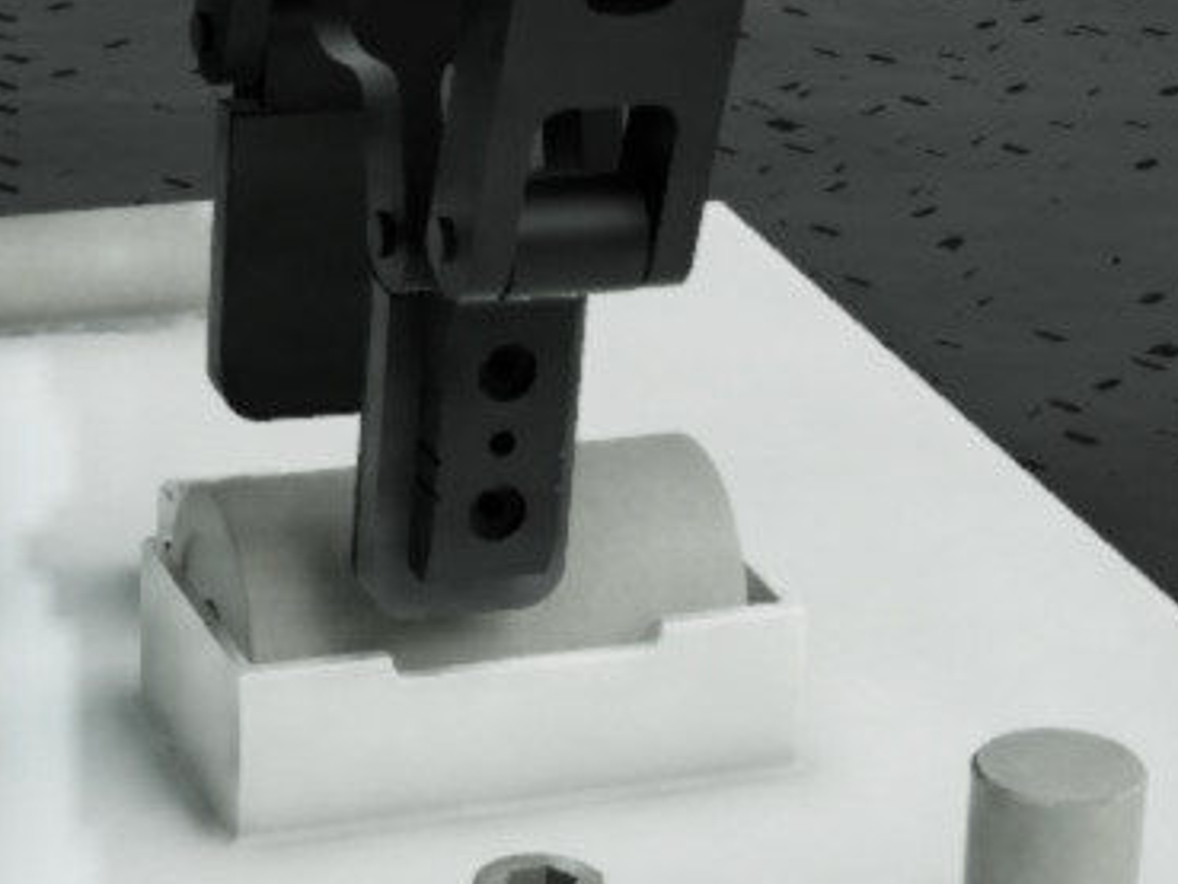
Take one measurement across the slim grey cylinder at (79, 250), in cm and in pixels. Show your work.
Physical size ≈ 1.5 cm
Opposite edges: (77, 211), (85, 321)
Size in pixels = √((85 - 77)² + (321 - 211)²) = 110 px
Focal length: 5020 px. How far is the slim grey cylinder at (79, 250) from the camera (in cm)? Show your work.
Distance from the camera = focal length · physical size / size in pixels = 5020 · 1.5 / 110 = 68.5 cm
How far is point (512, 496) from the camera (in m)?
0.528
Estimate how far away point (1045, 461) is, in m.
0.675
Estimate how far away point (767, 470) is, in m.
0.648
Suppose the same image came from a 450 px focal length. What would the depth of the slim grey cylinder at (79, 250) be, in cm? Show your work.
Distance from the camera = focal length · physical size / size in pixels = 450 · 1.5 / 110 = 6.1 cm
